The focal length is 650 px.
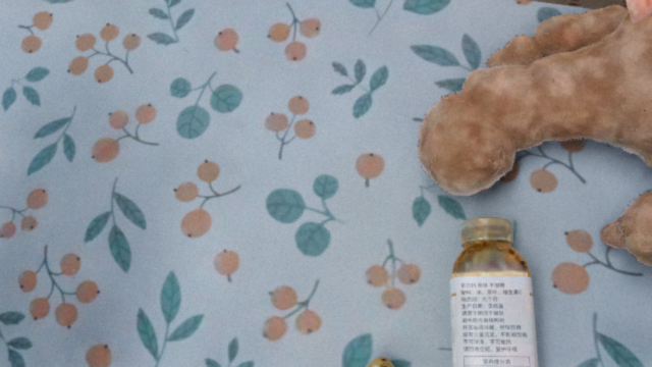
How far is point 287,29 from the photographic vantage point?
638 millimetres

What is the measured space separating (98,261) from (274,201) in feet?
0.563

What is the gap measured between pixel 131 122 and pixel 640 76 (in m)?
0.448

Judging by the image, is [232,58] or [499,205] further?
[232,58]

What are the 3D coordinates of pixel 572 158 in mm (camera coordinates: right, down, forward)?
(208, -21, 551)

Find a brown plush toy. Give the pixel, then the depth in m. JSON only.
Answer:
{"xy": [465, 145], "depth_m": 0.495}

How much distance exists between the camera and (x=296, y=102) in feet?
2.008

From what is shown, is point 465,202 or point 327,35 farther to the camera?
point 327,35

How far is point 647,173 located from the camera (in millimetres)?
537

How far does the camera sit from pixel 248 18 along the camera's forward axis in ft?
2.132

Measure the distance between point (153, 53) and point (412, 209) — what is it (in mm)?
307

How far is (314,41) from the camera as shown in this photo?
2.064 ft

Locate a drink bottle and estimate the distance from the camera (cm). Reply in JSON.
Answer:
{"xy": [479, 290], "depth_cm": 47.3}

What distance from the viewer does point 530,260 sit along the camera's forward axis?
0.531 metres

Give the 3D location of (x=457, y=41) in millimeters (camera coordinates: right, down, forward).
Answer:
(122, -131, 603)

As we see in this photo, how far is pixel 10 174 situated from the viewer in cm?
64.2

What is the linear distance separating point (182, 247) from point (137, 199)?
68 millimetres

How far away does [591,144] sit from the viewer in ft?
1.811

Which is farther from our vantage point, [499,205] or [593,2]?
[593,2]
